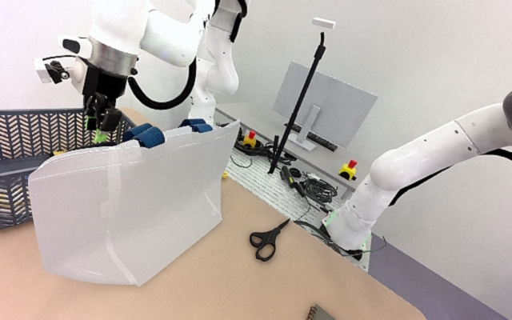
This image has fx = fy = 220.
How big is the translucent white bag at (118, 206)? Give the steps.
Physical size ≈ 37.2 cm
Opposite edges: (32, 214), (220, 197)
Apparent size = √((220 − 32)² + (214 − 197)²) = 189 px
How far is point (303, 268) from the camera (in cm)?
52.3
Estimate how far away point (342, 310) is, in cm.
46.4
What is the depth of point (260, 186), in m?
1.013
